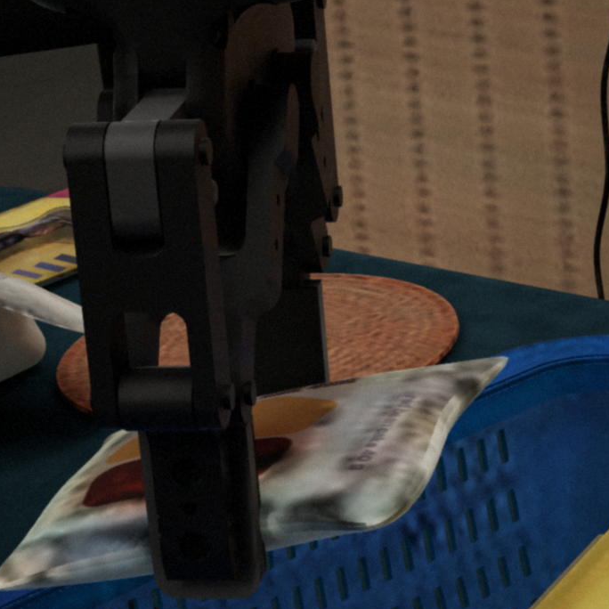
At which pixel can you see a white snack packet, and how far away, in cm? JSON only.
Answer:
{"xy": [323, 450], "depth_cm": 51.9}

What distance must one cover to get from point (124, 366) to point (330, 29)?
50.45 inches

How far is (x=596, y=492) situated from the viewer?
69.4 cm

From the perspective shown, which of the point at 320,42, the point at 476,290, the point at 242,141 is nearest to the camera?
the point at 242,141

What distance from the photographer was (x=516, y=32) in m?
1.64

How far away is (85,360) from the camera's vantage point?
0.99 m

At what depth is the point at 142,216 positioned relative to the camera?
45.7 cm

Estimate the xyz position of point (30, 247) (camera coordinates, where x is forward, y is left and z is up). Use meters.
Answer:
(1.134, 0.123, 0.026)

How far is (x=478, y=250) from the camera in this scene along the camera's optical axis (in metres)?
1.72

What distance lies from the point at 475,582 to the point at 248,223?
0.692ft

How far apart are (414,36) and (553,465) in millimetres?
1029

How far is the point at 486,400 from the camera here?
67.9cm

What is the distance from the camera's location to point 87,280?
0.46m

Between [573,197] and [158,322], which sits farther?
[573,197]

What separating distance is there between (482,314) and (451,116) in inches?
27.83

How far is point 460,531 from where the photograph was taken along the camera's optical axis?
0.67 meters

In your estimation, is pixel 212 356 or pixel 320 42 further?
pixel 320 42

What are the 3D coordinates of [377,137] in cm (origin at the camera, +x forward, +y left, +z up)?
(174.5, -5.1, 11.6)
